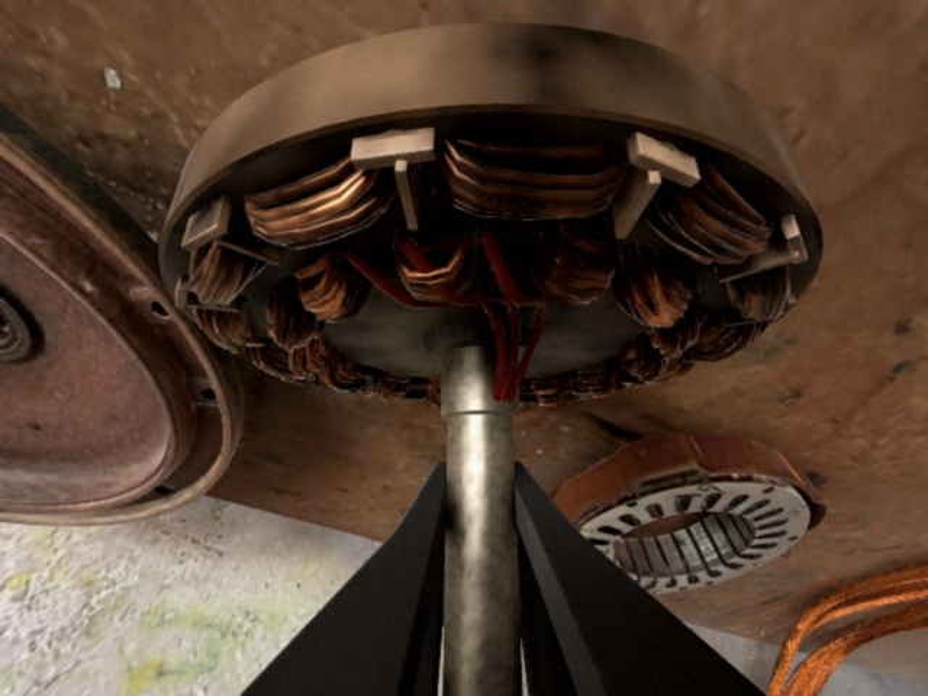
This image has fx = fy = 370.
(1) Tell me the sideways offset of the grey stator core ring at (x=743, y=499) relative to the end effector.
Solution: Right by 13.6 centimeters
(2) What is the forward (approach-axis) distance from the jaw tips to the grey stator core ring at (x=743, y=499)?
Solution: 5.7 centimeters
